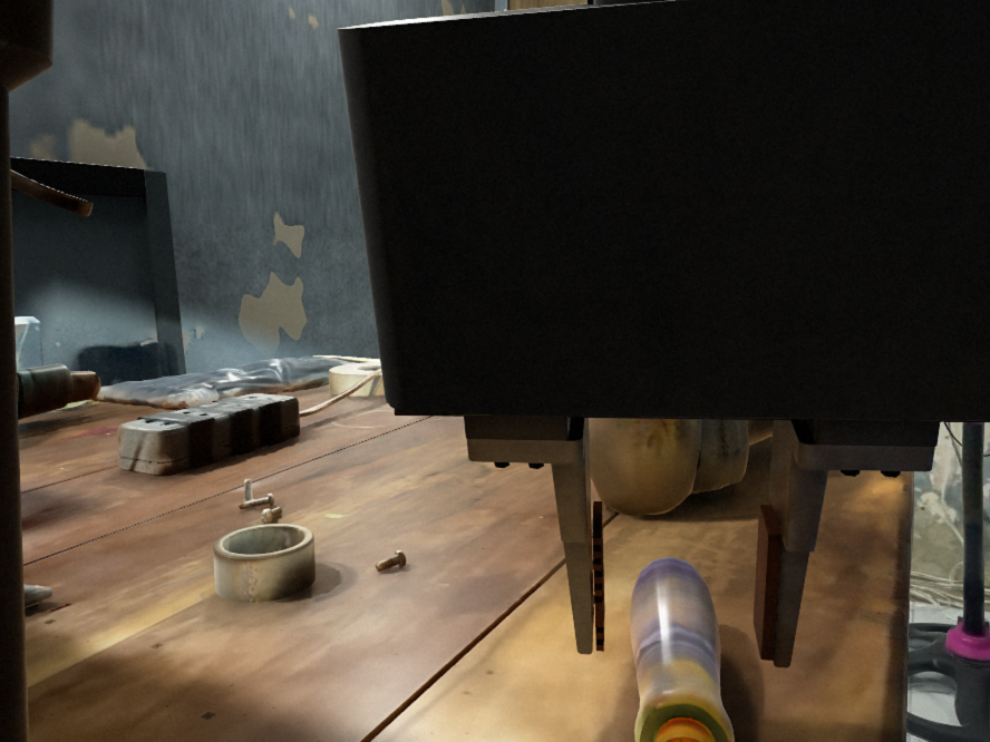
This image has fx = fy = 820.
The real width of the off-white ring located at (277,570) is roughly 3.9 cm.
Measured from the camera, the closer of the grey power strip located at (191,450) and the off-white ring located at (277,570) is the off-white ring.
